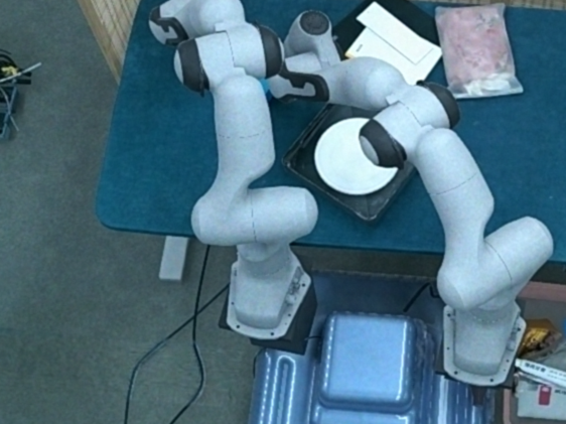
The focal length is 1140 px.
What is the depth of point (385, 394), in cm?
247.8
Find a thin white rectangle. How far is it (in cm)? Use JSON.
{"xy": [384, 23], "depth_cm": 296.2}
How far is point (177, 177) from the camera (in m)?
2.768
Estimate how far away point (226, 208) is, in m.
2.266
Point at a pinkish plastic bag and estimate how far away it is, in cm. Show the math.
Position in the image: (484, 58)
Endpoints: (442, 56), (509, 44)
Size in pixels = √((509 − 442)² + (56 − 44)²) = 68 px
Real size ≈ 17.9 cm
Distance = focal length × real size ÷ size in pixels = 1140 × 17.9 ÷ 68 = 300.1 cm
